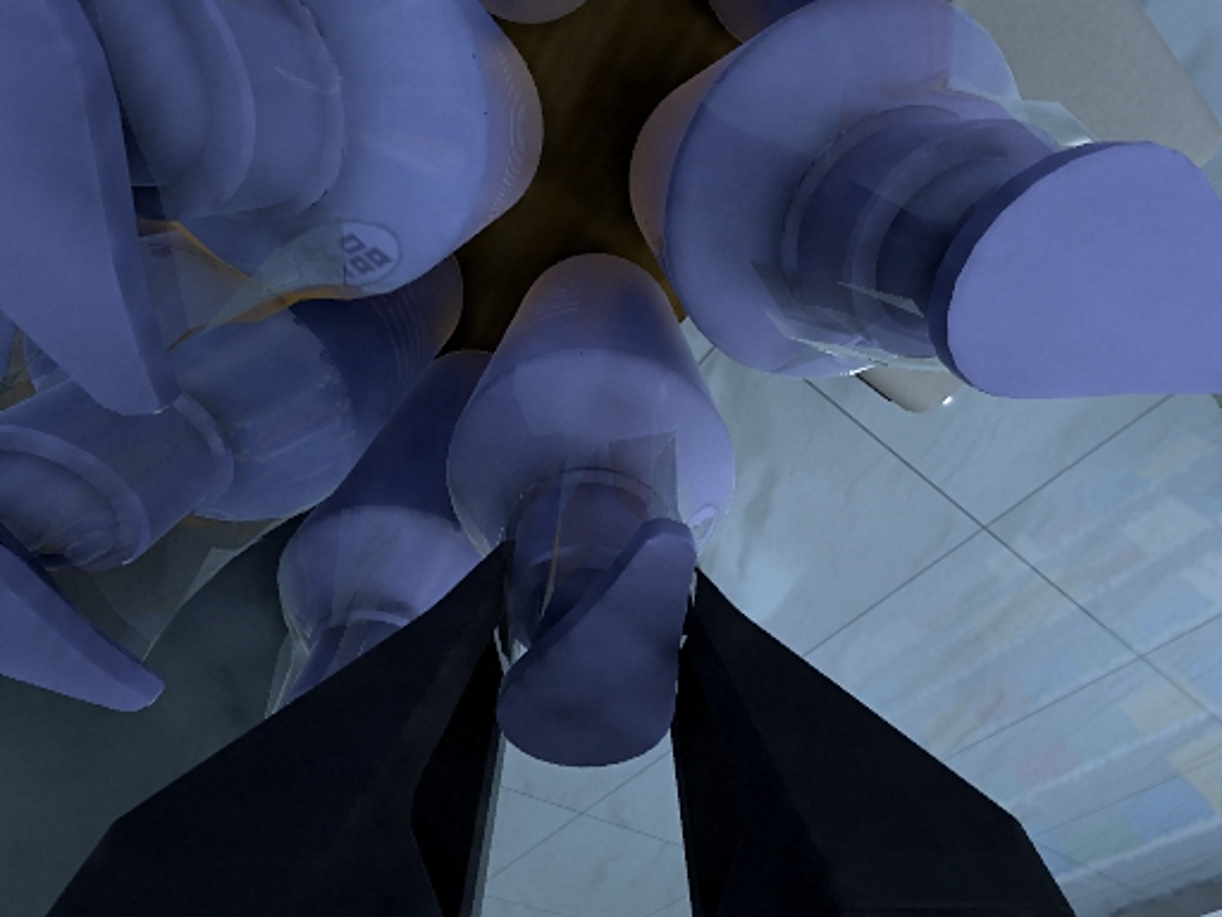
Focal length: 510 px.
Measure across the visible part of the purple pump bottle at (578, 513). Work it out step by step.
Physical span ≈ 7.2 cm
Opposite edges: (468, 537), (734, 480)
Apparent span = √((734 − 468)² + (537 − 480)²) = 272 px
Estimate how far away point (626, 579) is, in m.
0.07
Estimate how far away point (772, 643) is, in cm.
7.1
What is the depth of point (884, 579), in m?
1.26
